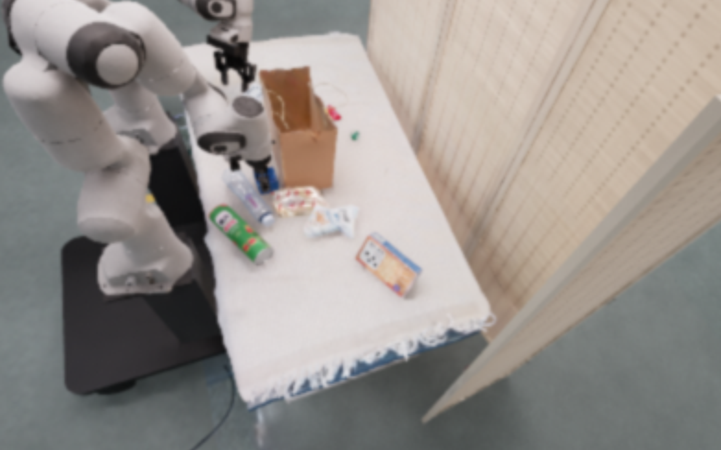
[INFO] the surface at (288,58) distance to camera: 1.85 metres
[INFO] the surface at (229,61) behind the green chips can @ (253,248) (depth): 0.22 metres
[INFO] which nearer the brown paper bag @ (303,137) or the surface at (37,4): the surface at (37,4)
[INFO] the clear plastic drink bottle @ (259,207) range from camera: 1.37 metres
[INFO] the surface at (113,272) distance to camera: 1.22 metres
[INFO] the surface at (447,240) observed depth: 1.41 metres
